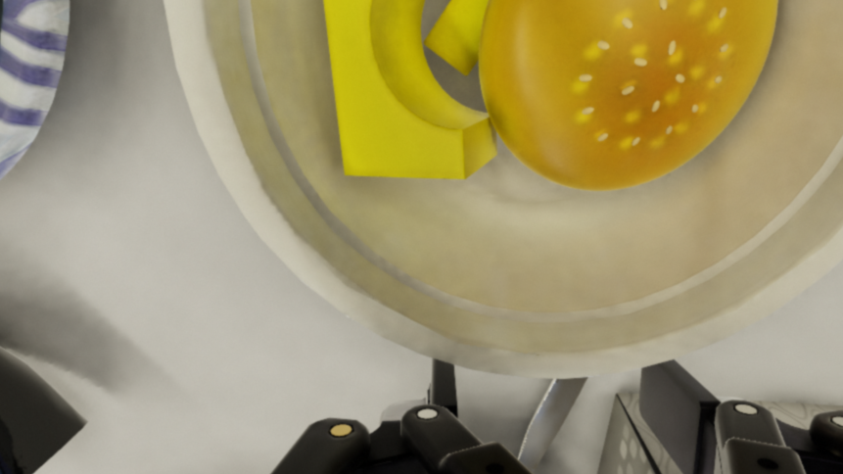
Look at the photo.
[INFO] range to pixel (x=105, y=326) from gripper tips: 15cm
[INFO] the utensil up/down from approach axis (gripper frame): down by 2cm
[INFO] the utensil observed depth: 19cm
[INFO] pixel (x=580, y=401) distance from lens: 20cm
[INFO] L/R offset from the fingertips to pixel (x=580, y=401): right by 2cm
